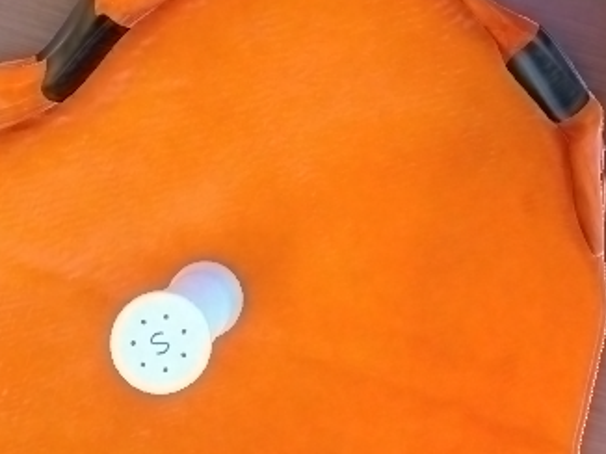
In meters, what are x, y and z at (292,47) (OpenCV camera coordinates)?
(-0.004, -0.073, 0.181)

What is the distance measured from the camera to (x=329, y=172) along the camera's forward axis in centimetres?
18.6

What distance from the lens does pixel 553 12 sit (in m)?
0.176

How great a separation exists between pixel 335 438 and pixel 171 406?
6.5cm

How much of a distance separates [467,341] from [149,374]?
117mm

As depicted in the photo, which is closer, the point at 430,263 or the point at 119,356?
the point at 119,356

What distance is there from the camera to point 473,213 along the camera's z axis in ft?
0.605

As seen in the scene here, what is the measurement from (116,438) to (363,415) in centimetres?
9.6

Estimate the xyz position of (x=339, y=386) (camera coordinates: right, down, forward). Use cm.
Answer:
(1.5, 5.9, 19.6)

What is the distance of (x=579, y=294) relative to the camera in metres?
0.184

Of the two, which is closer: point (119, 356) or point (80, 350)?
point (119, 356)

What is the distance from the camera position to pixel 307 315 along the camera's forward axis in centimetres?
19.3

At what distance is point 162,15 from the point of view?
0.603ft

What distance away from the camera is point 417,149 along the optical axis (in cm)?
18.3

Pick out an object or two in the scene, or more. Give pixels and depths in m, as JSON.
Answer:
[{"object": "white spool shaped shaker", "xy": [142, 348], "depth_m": 0.148}]

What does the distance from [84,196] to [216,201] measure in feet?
0.171

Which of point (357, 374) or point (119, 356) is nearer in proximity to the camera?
point (119, 356)

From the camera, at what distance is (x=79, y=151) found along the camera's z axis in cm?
19.2
